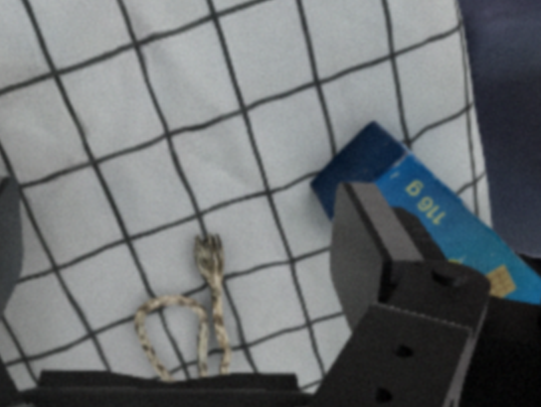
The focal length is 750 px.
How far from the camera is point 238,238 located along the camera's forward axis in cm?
39.9

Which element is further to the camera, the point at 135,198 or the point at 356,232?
the point at 135,198

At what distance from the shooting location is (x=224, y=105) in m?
0.354

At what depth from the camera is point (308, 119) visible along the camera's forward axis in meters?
0.373

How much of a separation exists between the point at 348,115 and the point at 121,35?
4.74 inches

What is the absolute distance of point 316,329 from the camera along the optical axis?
0.443m

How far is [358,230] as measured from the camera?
13.5 centimetres

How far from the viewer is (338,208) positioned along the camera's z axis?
15.2 cm

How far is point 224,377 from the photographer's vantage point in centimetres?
9.0

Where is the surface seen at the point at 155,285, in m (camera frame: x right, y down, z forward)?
(-0.062, 0.044, 0.397)

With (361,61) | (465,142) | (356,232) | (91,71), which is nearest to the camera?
(356,232)

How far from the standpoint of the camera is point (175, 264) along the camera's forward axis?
0.395 meters

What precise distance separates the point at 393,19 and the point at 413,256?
258mm

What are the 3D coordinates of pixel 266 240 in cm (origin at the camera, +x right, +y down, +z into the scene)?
(-0.2, 2.0, 40.2)

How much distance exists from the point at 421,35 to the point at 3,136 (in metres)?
0.205

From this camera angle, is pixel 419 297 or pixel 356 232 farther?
pixel 356 232
